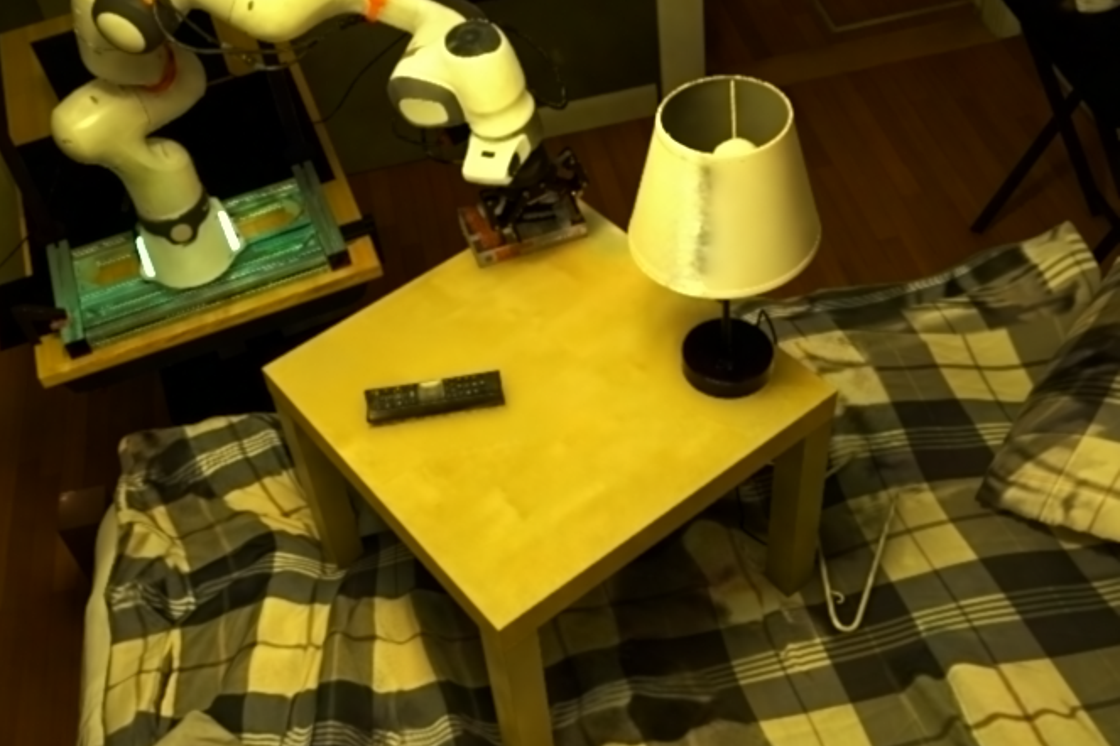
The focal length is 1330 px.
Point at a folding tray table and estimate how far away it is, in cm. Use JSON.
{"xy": [1092, 48], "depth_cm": 275.1}
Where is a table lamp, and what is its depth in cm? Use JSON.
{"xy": [705, 221], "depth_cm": 146.4}
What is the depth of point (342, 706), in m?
1.903
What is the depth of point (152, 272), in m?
2.267
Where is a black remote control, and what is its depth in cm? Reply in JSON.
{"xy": [483, 394], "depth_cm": 173.7}
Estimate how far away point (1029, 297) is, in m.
2.264
